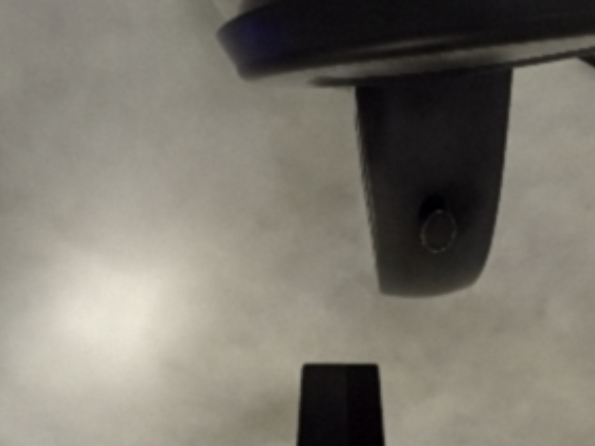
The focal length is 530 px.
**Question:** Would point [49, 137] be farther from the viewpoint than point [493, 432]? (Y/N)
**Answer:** N.

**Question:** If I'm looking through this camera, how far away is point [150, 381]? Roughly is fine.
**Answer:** 51cm.

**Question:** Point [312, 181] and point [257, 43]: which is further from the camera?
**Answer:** Point [312, 181].

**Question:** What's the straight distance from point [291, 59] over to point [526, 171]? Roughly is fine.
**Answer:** 36cm.

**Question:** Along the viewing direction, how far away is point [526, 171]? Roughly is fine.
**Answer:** 39cm.

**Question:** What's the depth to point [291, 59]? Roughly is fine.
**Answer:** 6cm.

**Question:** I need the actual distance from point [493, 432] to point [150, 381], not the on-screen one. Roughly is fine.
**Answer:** 33cm.

